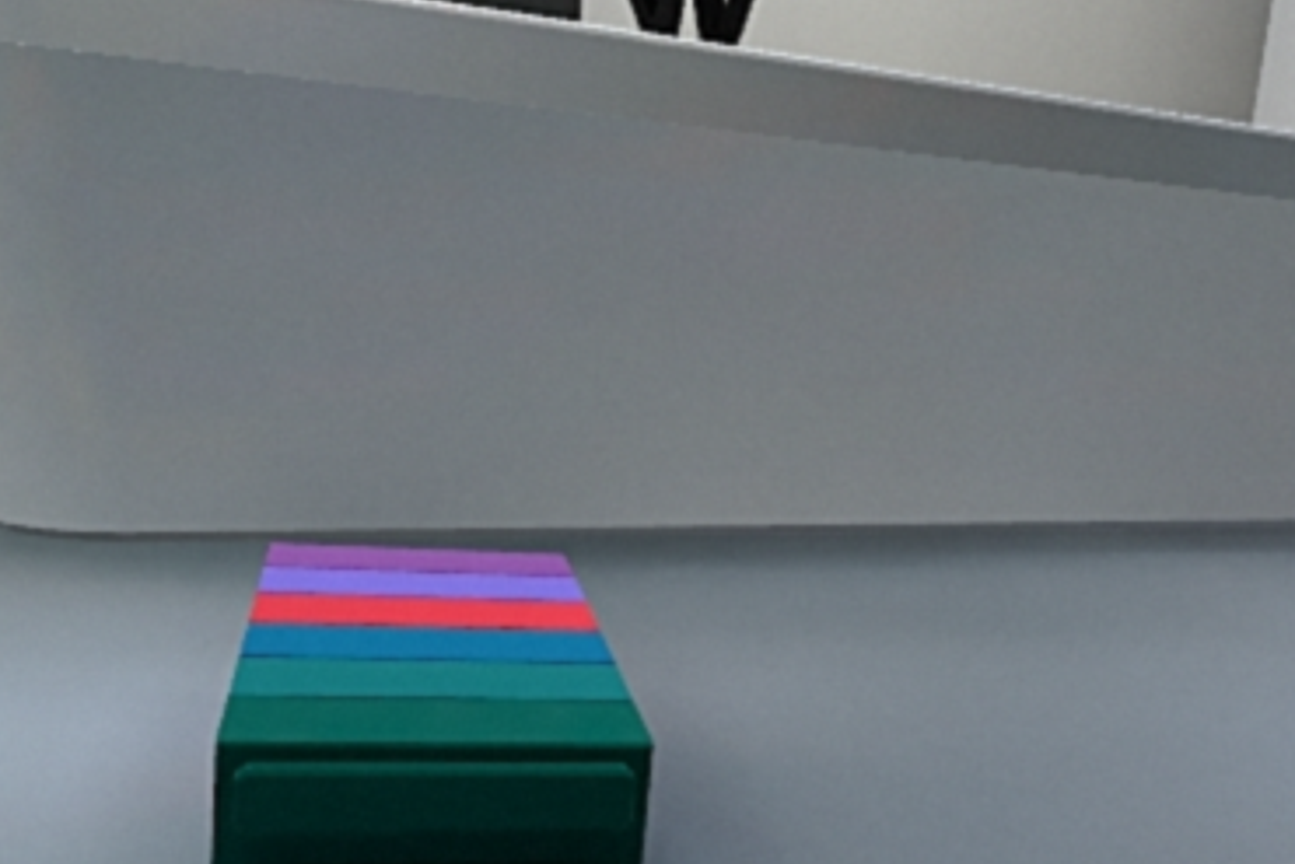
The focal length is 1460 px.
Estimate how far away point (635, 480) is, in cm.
24.5
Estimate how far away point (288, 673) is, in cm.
11.9
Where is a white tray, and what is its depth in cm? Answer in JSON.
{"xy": [344, 327], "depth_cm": 21.6}
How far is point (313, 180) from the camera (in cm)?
20.8
